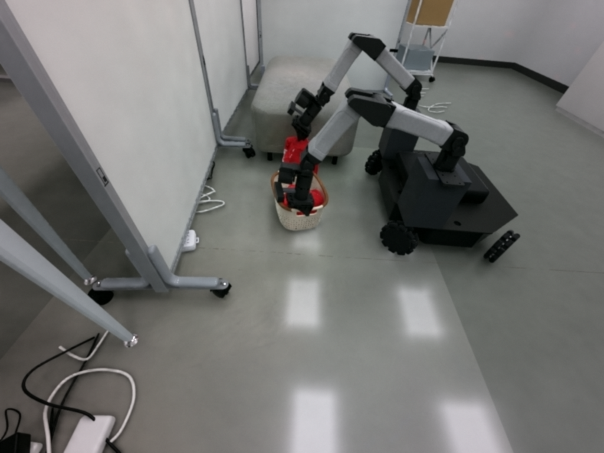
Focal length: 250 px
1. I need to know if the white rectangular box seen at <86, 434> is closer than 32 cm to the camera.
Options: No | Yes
No
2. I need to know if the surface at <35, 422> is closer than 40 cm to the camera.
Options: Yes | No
No
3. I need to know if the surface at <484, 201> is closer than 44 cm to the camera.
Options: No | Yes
No
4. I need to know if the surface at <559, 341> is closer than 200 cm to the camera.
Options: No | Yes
Yes
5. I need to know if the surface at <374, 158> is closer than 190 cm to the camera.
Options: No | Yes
Yes
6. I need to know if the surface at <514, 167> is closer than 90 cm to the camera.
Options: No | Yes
No
